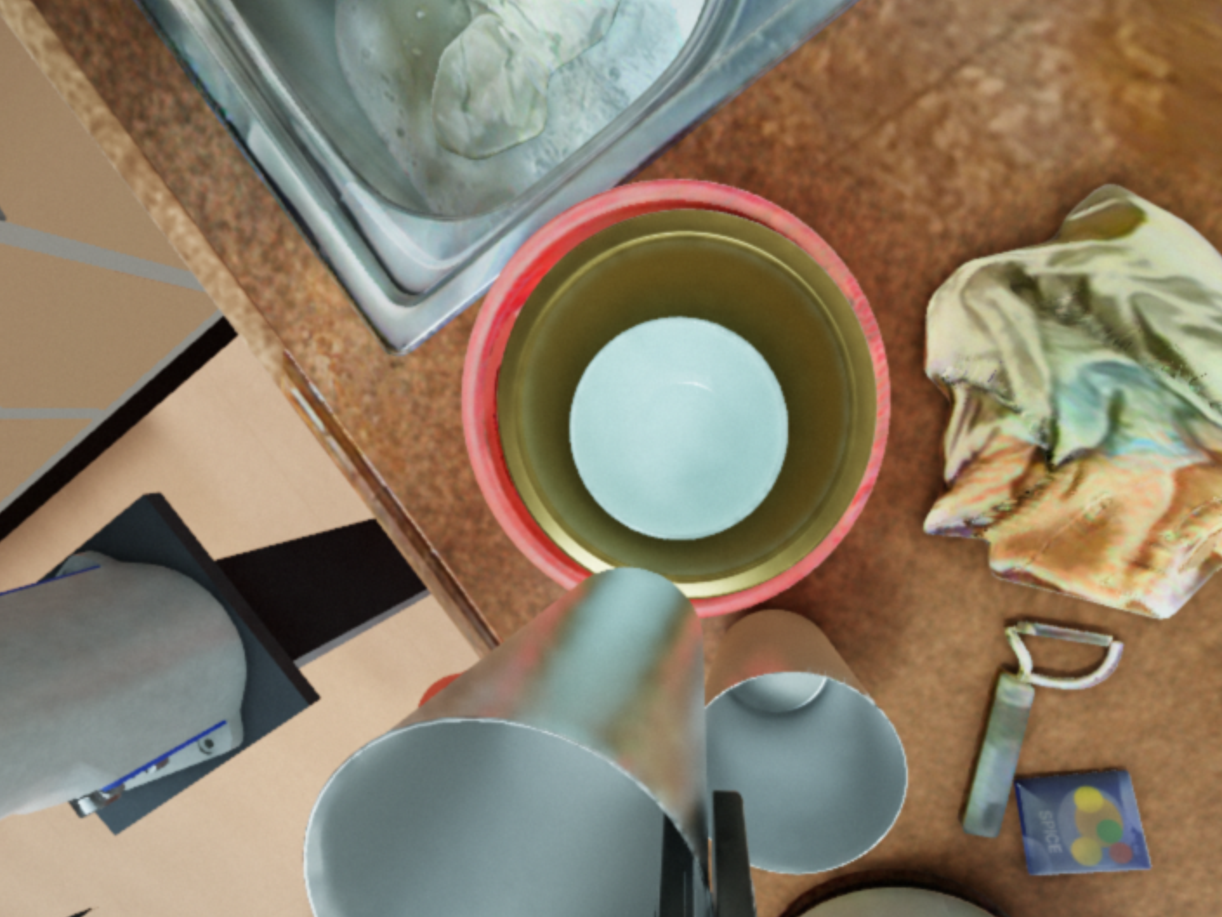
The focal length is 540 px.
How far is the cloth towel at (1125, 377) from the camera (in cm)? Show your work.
True span: about 24.4 cm
Edges: (1125, 189), (1125, 611)
Apparent span = 611 - 189 = 422 px
Distance = focal length * true span / apparent span = 540 * 24.4 / 422 = 31.2 cm
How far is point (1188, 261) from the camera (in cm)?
29.5
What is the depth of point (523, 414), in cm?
28.6
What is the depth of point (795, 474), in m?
0.331
